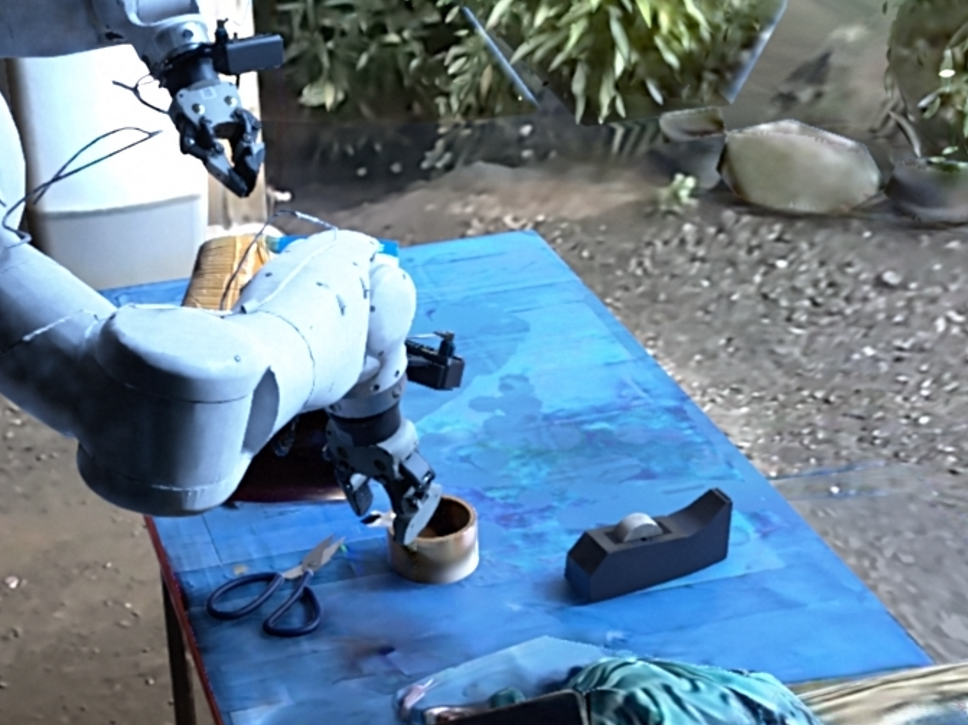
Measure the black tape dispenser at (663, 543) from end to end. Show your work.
Physical size ~ 16.5 cm
Edges: (564, 576), (731, 521)
Size in the image = sqrt((731 - 564)**2 + (576 - 521)**2) = 176 px
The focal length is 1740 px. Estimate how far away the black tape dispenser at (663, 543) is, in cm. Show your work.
Distance = focal length * physical size / size in the image = 1740 * 16.5 / 176 = 163.1 cm
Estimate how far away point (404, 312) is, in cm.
135.5
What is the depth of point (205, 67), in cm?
181.7
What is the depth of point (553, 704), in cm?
137.1
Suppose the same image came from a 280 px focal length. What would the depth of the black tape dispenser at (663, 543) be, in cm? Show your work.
Distance = focal length * physical size / size in the image = 280 * 16.5 / 176 = 26.2 cm
